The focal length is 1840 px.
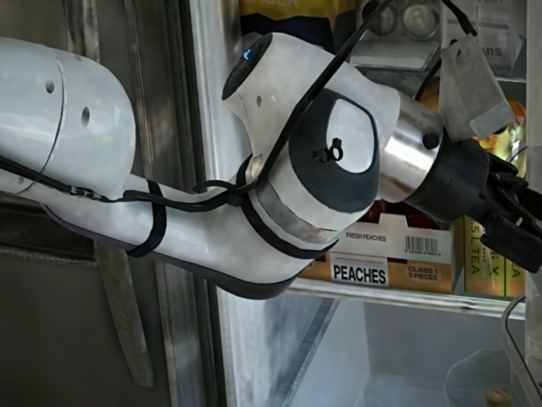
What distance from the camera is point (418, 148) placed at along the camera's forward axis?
153.0cm

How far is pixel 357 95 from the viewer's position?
1509 mm

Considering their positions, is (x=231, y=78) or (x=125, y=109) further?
(x=231, y=78)

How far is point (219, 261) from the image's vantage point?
4.898ft

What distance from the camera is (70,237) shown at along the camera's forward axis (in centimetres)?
221.0

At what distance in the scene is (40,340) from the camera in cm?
225.9

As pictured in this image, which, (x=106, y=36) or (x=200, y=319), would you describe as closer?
(x=106, y=36)

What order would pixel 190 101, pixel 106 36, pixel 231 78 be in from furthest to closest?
pixel 190 101 > pixel 106 36 > pixel 231 78

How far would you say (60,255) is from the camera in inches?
86.15

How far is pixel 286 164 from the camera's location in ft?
4.701

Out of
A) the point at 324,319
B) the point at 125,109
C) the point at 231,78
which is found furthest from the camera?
the point at 324,319

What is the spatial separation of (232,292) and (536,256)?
0.259 m

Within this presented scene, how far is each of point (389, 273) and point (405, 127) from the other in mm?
888

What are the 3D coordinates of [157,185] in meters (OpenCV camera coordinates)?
(-0.091, -0.014, 1.478)

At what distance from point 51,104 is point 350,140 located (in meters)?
0.272

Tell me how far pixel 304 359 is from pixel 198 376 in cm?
30.3

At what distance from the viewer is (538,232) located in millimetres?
1570

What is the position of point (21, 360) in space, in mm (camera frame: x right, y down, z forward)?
(-310, 195, 2288)

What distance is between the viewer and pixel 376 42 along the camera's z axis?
2218 mm

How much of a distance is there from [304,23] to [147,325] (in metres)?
0.404

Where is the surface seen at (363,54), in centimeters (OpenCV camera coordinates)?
(11.0, -17.7, 218.7)

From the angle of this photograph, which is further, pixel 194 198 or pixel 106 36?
pixel 106 36

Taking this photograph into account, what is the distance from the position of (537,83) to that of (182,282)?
1.843ft
